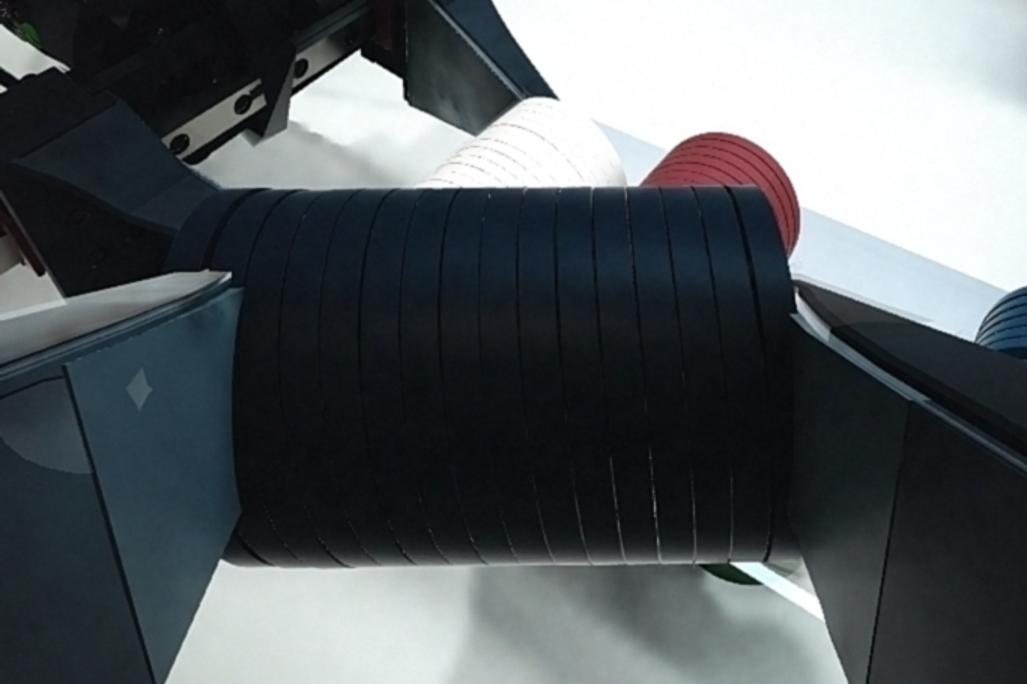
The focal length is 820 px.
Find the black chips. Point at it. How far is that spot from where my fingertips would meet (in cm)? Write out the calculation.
Where the fingertips would meet: at (526, 328), depth ≈ 8.2 cm
Black chips: at (496, 304), depth ≈ 6.9 cm
Ahead = object depth − fingertip depth = 6.9 − 8.2 = -1.3 cm
Right of the fingertips ≈ -0.2 cm
Down from the fingertips ≈ -0.3 cm
Distance = √(ahead² + right² + down²) = √((-1.3)² + (-0.2)² + (-0.3)²) = 1.3 cm
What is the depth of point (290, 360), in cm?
6.7
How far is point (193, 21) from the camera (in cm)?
21.2
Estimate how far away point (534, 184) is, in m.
0.176
